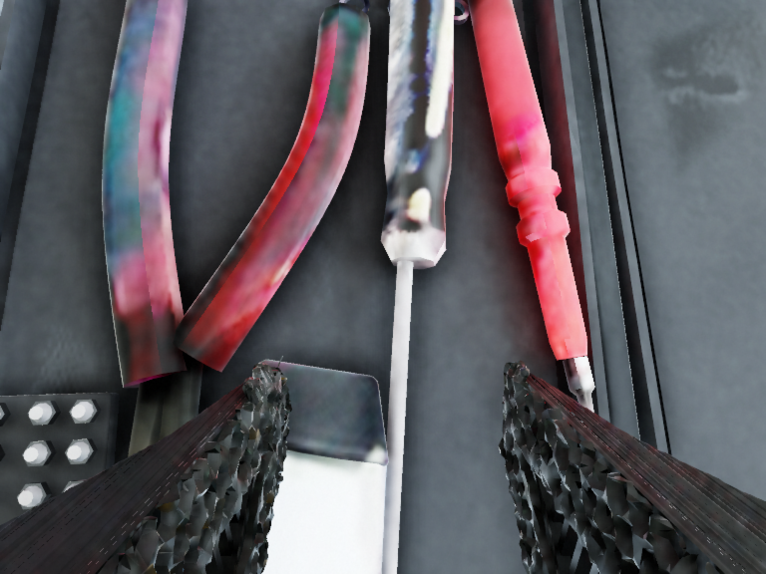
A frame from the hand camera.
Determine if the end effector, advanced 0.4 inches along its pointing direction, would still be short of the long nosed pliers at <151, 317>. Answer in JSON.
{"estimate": true}
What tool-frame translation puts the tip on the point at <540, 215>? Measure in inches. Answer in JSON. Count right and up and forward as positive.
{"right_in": 1.7, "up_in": 0.7, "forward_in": 2.2}
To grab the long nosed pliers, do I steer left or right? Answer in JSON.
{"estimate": "left"}
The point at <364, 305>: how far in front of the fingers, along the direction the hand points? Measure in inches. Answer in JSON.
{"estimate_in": 1.8}
